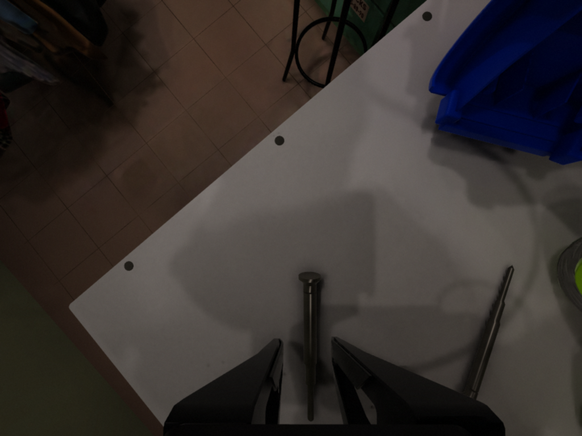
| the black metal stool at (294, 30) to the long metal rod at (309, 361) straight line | 114 cm |
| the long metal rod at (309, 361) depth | 12 cm |
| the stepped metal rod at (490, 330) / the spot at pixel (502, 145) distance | 12 cm |
